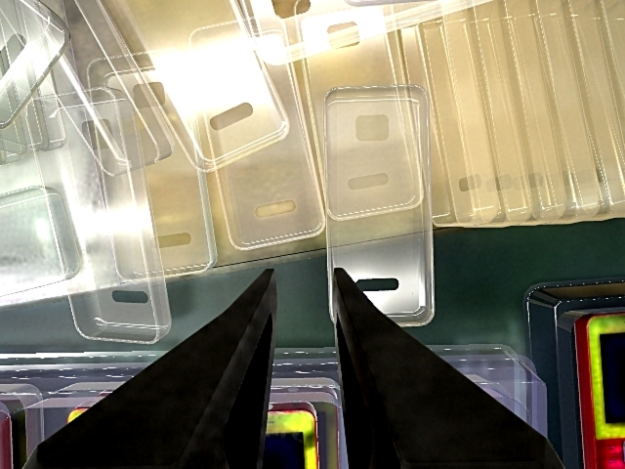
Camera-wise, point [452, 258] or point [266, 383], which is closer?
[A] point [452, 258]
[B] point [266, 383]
[B]

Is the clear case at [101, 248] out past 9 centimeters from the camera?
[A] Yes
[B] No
[A]

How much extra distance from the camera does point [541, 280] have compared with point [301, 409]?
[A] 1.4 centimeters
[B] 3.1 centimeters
[B]

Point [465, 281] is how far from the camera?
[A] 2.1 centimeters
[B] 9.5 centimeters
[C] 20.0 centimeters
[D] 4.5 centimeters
[C]

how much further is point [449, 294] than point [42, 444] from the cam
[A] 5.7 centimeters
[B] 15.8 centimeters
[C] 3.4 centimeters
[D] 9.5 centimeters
[B]

